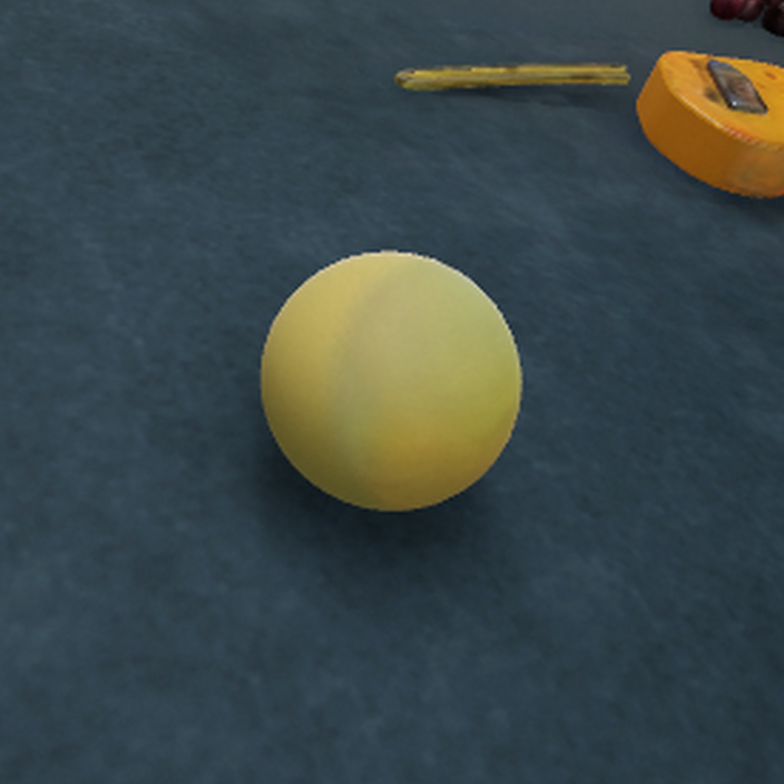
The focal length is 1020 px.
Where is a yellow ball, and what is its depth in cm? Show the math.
Pixel: (418, 424)
Edge pixels: (261, 382), (521, 382)
Size in the image = 521 - 261 = 260 px
True size ≈ 5.8 cm
Distance = focal length · true size / size in the image = 1020 · 5.8 / 260 = 22.8 cm
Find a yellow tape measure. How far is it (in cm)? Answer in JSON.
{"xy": [725, 100], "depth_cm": 39.9}
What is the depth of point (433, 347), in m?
0.21
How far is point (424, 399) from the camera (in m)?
0.21
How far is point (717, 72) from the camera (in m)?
0.41
